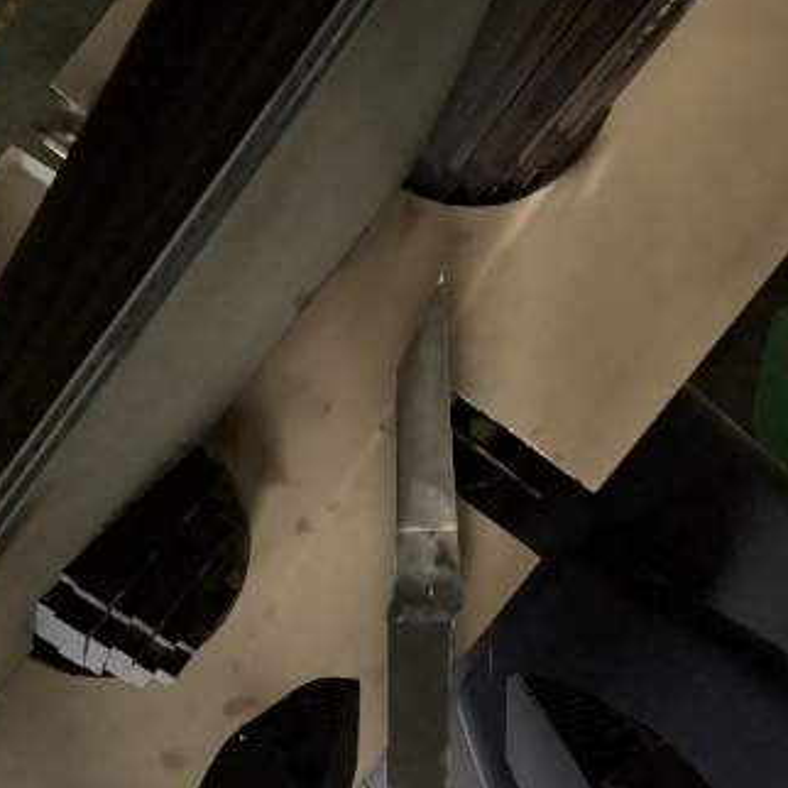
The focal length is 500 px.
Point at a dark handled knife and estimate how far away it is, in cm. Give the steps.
Location: (422, 419)
Edge pixels: (394, 562), (459, 563)
Apparent span = sqrt((459 - 394)^2 + (563 - 562)^2) = 65 px
Real span: about 2.2 cm
Distance = focal length * real span / apparent span = 500 * 2.2 / 65 = 16.9 cm
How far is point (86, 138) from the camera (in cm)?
8.2
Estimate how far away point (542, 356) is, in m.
0.17
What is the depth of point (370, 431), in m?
0.17
